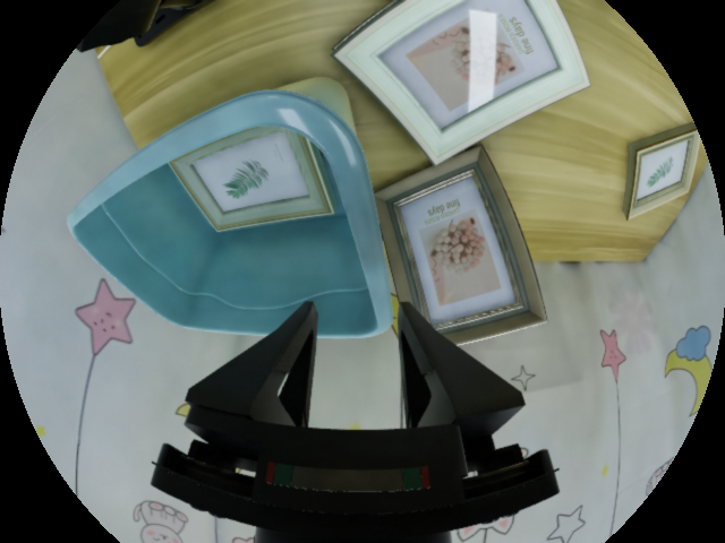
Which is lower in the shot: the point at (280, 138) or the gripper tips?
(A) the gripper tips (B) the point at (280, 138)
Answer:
A
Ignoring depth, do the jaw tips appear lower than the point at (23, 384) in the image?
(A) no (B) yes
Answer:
A
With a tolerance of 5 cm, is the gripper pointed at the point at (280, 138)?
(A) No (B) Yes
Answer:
A
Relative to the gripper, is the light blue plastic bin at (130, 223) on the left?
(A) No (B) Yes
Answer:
B
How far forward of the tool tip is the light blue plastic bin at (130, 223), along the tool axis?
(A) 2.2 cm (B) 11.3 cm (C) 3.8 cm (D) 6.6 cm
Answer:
B
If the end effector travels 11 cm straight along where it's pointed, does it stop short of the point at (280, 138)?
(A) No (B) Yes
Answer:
B
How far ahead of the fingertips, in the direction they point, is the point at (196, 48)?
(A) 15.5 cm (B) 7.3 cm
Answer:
A
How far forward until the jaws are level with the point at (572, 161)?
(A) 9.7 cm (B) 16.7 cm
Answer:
B
